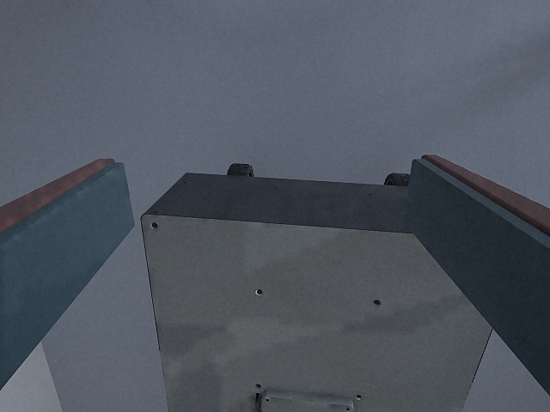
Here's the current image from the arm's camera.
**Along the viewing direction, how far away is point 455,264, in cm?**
7.4

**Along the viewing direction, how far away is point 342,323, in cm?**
57.4

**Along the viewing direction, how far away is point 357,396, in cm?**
64.8

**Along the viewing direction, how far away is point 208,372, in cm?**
65.4

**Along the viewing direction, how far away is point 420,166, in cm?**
9.0

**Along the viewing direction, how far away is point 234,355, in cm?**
62.9

